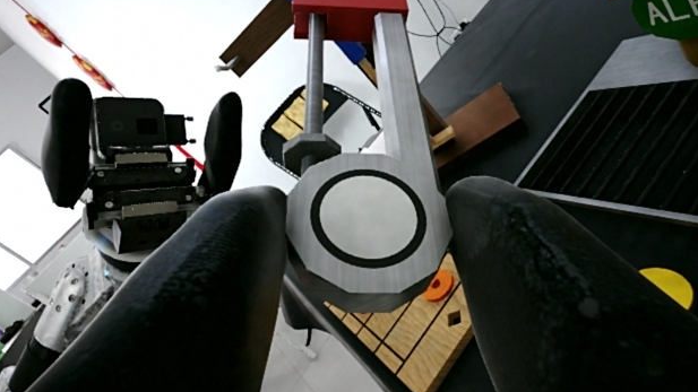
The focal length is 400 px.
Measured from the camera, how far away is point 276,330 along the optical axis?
162.4 centimetres

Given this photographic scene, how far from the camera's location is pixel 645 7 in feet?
0.75

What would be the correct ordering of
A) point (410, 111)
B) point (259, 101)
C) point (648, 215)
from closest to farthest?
point (410, 111)
point (648, 215)
point (259, 101)

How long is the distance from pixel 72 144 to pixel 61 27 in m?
1.62

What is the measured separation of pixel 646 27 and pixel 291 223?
270 millimetres

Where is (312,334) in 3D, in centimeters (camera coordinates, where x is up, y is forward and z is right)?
(-60.8, 178.0, -16.1)

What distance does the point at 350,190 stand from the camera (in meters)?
0.09

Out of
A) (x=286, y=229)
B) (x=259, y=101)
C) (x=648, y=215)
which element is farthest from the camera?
(x=259, y=101)

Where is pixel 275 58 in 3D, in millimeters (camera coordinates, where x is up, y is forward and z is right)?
(593, 1674, -316)

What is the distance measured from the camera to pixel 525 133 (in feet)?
1.18

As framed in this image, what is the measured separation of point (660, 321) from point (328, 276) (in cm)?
4.8

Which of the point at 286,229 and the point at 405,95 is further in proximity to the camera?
the point at 405,95

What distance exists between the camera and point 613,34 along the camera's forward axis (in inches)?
14.49

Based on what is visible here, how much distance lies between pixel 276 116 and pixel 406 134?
1554mm

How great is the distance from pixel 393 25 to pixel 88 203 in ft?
0.63

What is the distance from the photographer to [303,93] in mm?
1642

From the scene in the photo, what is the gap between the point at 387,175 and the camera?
0.09m

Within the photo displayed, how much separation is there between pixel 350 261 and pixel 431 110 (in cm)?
34.0

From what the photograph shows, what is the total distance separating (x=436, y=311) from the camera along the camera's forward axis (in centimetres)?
28.2

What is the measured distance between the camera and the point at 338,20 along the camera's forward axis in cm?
13.0

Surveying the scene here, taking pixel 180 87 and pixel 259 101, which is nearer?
pixel 180 87

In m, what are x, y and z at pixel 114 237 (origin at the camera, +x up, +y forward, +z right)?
(-0.024, 0.229, -0.136)

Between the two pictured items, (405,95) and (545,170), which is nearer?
(405,95)
